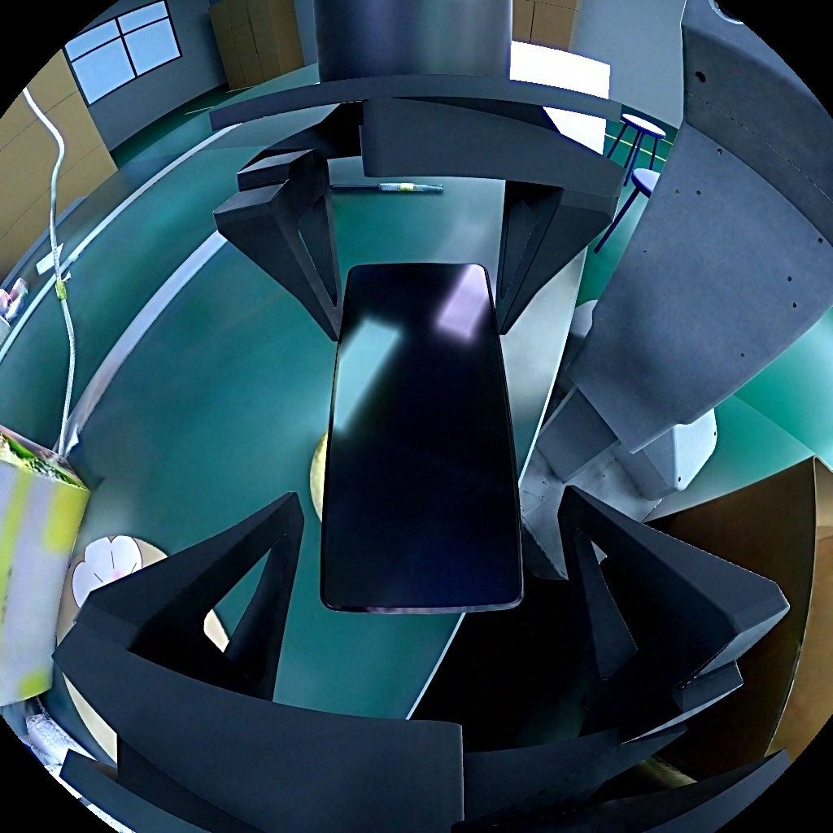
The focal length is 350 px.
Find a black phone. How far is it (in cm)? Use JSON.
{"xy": [432, 451], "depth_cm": 12.6}
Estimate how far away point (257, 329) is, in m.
0.280
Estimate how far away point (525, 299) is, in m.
0.121
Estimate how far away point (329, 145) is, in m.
0.098
